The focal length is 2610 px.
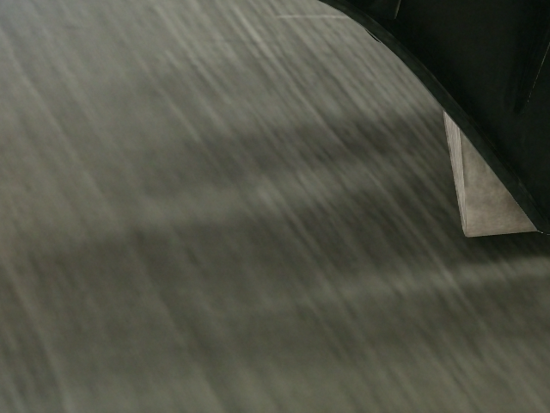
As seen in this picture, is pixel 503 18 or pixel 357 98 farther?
pixel 357 98

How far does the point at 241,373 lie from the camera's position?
60.3 cm

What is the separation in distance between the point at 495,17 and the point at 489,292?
74 mm

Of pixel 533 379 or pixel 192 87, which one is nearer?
pixel 533 379

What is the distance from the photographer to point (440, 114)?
0.695m

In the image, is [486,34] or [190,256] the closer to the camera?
[486,34]

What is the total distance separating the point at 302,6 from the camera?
2.470ft

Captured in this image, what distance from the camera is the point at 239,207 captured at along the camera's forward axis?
664 mm

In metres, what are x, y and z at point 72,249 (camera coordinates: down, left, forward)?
(0.011, 0.051, 0.653)

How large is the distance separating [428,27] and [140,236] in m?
0.110

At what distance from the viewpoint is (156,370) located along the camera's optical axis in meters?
0.607

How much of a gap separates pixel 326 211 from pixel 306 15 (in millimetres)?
105

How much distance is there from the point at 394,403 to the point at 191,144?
130 millimetres

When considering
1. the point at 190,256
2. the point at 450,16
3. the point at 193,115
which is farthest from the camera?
the point at 193,115

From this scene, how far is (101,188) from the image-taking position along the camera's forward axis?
0.677 m

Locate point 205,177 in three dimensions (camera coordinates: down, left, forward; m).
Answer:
(-0.007, 0.018, 0.677)

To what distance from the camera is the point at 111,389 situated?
0.602 meters

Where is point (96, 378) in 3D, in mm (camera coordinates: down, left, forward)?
(40, 41, 606)

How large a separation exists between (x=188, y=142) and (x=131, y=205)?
0.033 meters

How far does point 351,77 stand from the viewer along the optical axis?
0.715 meters

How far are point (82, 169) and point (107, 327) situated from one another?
75 mm

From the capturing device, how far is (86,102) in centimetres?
71.6

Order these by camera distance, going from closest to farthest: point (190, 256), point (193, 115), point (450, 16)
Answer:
point (450, 16)
point (190, 256)
point (193, 115)
